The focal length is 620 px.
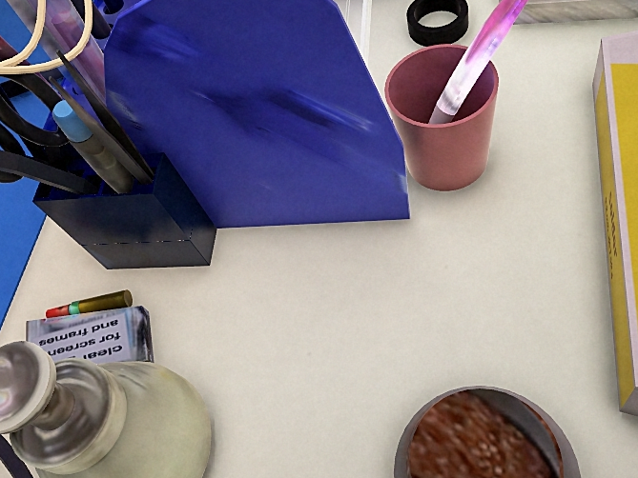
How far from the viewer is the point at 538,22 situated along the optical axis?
1.297 ft

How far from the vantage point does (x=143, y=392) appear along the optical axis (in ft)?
0.890

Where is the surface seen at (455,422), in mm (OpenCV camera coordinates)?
(52, 70, 236)

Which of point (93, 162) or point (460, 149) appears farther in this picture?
point (460, 149)

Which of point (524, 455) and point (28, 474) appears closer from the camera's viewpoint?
point (524, 455)

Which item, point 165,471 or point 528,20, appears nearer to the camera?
point 165,471

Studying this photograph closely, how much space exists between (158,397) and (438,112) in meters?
0.197

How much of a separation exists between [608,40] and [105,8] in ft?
0.925

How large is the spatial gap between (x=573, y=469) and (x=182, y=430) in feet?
0.532

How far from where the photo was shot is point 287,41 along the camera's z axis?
24.0 centimetres

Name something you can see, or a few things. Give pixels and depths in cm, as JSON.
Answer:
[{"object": "tweezers", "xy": [120, 149], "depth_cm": 26.9}, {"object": "black ring", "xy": [447, 31], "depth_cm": 39.5}]

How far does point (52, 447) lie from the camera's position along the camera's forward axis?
0.241 metres

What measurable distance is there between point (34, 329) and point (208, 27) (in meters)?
0.210

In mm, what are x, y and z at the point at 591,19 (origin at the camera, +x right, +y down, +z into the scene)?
(171, -138, 387)

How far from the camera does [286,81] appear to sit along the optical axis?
25.8 cm

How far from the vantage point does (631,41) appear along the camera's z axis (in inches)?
12.85

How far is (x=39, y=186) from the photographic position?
31.6cm

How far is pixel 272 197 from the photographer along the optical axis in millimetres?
335
